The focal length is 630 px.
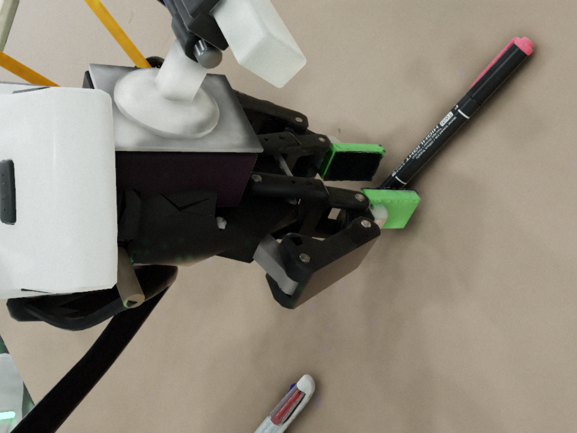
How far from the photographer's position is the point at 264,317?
43.4cm

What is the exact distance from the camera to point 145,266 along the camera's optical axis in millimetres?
329

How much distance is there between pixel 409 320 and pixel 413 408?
4.6cm

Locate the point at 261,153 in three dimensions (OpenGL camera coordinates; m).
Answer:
(-0.014, 0.032, -0.316)

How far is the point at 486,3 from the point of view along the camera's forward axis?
1.142 feet

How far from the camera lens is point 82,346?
2.015ft

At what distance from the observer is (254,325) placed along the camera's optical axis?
17.32 inches

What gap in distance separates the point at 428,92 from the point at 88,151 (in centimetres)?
23.2

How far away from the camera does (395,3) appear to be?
39.7cm

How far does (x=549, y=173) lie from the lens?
304 mm

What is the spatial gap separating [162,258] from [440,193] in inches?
6.37

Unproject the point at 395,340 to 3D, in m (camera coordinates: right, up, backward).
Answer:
(0.060, -0.070, -0.352)

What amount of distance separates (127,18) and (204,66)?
483 millimetres

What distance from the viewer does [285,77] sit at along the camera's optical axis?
21.6 cm

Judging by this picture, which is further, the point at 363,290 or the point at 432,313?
the point at 363,290

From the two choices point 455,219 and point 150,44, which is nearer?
point 455,219

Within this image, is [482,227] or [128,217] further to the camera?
[482,227]
